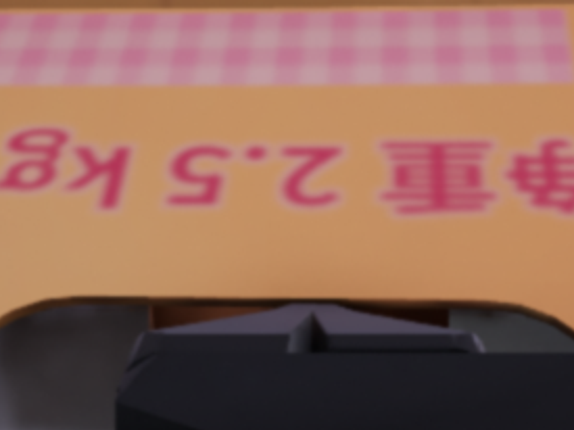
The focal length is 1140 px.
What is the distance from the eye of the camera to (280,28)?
0.238m

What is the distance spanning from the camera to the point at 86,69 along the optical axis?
235 millimetres

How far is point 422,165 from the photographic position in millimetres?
211

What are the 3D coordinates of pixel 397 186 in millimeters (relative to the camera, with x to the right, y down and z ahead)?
(20, -5, 208)

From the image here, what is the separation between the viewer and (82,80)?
233 mm

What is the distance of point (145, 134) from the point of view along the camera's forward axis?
22.2cm

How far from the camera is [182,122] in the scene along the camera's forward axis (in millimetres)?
223

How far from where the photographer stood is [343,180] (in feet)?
0.691

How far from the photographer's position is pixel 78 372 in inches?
9.59

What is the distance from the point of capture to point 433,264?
197mm

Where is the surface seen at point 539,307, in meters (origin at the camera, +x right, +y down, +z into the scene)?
(0.042, 0.015, 0.189)
